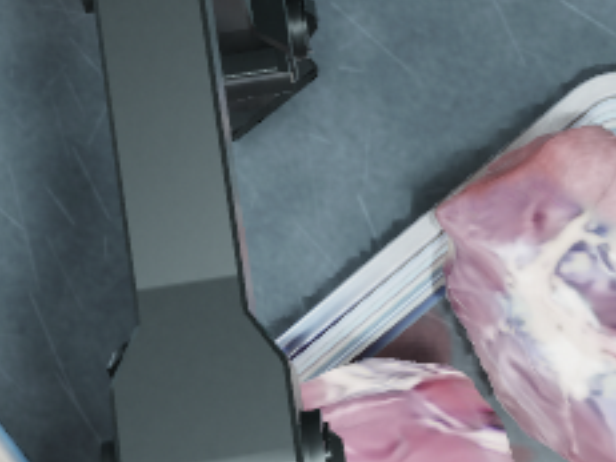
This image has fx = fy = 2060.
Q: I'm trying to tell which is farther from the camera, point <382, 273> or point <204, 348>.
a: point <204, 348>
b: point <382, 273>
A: b
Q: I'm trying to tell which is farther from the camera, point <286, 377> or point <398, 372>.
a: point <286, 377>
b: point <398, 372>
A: b
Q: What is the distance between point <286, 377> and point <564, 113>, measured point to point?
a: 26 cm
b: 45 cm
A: b
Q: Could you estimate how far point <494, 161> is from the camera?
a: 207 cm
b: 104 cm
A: b
